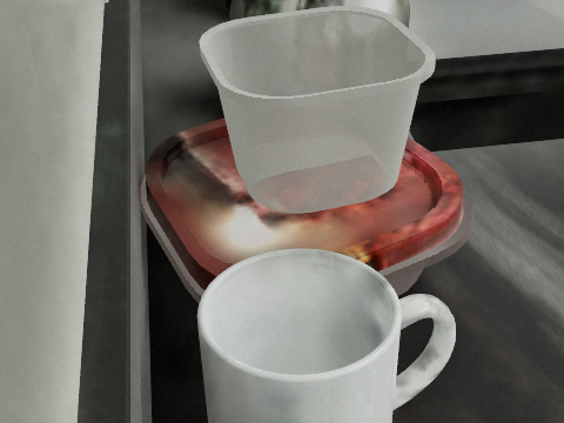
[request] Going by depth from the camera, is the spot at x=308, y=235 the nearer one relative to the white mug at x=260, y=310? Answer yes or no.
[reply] No
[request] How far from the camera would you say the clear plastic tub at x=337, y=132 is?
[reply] 0.428 metres
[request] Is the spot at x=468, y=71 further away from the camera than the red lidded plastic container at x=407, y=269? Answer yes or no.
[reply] Yes
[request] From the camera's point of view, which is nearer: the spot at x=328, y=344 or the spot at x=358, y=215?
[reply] The spot at x=328, y=344
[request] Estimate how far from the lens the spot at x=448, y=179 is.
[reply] 0.473 metres
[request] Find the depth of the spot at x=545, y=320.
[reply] 0.462 metres
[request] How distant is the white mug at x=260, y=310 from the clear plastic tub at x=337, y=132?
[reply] 0.102 metres
